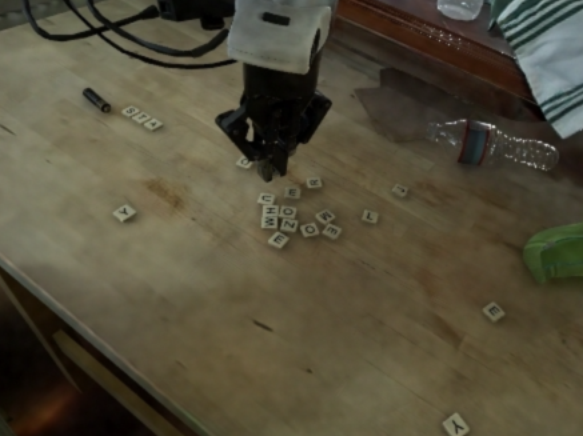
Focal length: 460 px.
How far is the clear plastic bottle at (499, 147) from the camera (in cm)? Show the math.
True size ~ 19.0 cm
Edge pixels: (427, 133), (557, 159)
Apparent size = sqrt((557 - 427)**2 + (159 - 133)**2) = 133 px
Distance = focal length * true size / apparent size = 460 * 19.0 / 133 = 65.7 cm
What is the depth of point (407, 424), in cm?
42.3
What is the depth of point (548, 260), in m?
0.588
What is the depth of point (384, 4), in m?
0.672
